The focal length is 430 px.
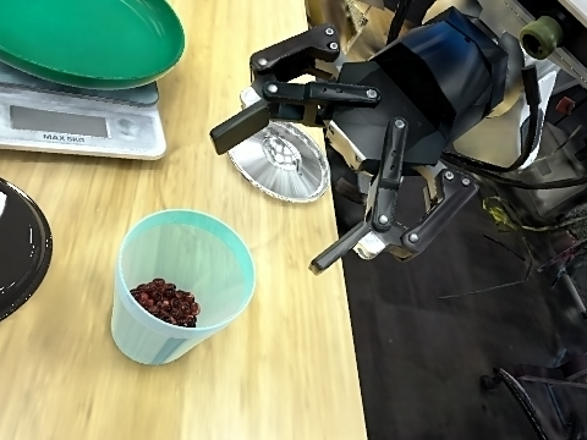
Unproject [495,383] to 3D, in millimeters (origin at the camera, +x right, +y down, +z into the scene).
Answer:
(714, 576, 1464)

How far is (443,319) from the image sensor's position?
1.613 m

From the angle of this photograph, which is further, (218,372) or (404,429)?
(404,429)

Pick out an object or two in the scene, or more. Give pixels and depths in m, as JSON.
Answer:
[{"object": "teal cup", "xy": [186, 262], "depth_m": 0.289}, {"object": "red beans", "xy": [155, 292], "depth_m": 0.290}]

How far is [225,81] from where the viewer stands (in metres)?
0.483

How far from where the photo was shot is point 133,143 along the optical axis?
35.1cm

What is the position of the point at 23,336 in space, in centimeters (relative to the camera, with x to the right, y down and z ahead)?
(-15.4, 6.7, 25.6)

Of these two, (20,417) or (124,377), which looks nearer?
(20,417)

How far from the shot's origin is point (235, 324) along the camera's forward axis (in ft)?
1.051

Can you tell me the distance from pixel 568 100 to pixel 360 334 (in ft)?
3.891

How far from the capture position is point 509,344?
1718mm

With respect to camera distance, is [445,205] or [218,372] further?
[218,372]

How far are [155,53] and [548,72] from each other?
1.088ft

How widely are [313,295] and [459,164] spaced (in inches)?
6.45

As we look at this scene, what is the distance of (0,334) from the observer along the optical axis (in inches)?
9.90

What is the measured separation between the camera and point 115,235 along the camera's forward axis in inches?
12.49

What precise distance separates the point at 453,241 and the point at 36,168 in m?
1.878

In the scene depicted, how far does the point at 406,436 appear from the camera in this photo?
1.249 meters
